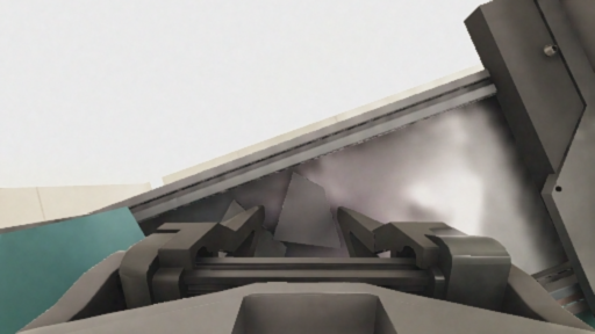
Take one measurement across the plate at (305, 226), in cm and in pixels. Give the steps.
Physical size ~ 4.8 cm
Opposite edges: (306, 244), (323, 187)
Size in pixels = sqrt((323 - 306)**2 + (244 - 187)**2) = 59 px
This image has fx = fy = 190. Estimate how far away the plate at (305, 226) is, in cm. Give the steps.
Distance from the camera = focal length * physical size / size in pixels = 190 * 4.8 / 59 = 15.5 cm
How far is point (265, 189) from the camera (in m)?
0.163
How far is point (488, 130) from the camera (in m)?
0.161
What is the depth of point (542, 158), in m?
0.130
